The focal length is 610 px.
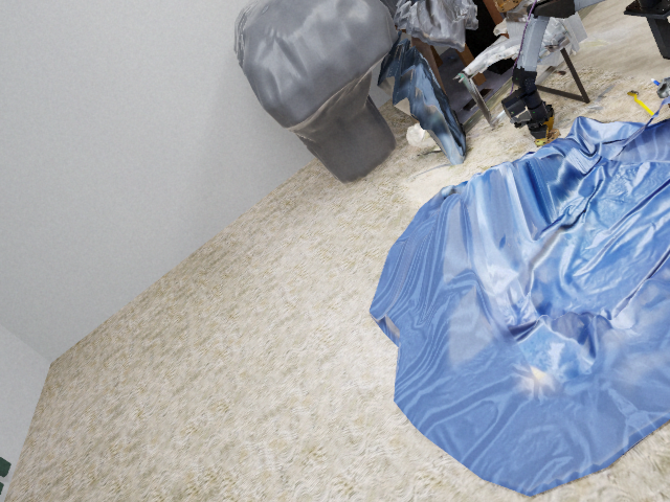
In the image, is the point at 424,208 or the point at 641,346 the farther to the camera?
the point at 424,208

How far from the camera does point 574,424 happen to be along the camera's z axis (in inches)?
54.09

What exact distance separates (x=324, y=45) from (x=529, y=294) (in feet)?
4.041

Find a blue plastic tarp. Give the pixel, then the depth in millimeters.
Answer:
[549, 323], 1610 millimeters

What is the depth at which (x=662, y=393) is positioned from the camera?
4.280 feet

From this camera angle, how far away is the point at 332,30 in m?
2.325

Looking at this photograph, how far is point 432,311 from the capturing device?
185.1 centimetres

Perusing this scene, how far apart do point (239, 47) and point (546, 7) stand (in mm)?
1338

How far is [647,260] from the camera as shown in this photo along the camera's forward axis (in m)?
1.587

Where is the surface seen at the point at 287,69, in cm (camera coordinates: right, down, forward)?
(-18.3, -69.7, 235.6)

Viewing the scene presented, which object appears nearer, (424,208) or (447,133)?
(424,208)

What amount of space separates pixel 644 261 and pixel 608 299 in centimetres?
14.0

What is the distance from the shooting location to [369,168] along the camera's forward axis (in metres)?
2.935

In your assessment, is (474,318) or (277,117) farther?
(277,117)

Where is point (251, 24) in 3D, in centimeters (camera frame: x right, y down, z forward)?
(-32.8, -89.3, 241.8)

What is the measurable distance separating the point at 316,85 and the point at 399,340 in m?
1.071

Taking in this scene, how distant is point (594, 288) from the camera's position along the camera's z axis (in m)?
1.628

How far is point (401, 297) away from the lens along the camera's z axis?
2.013 metres
